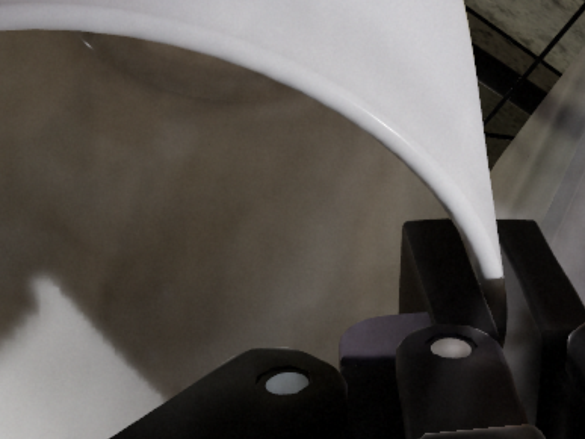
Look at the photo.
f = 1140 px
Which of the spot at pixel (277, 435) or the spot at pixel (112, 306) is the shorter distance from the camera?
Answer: The spot at pixel (277, 435)
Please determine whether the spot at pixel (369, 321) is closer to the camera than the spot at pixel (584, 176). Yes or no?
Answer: Yes
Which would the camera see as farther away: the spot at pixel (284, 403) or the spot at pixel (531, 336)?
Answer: The spot at pixel (531, 336)
